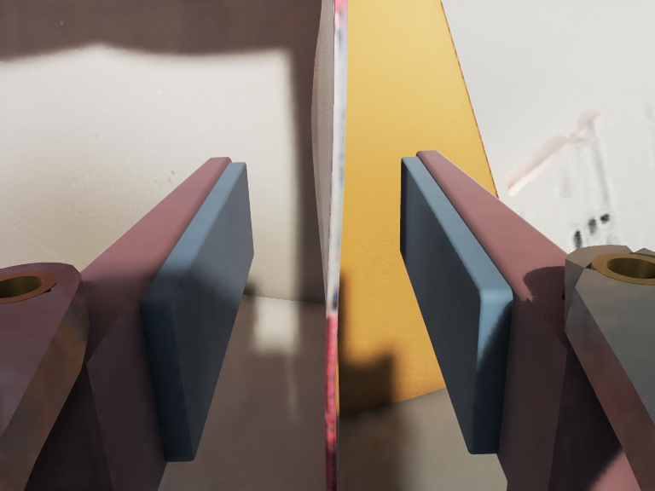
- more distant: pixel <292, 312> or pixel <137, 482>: Pixel <292, 312>.
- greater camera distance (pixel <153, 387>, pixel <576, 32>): Pixel <576, 32>.
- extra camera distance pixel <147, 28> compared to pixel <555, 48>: 5cm.
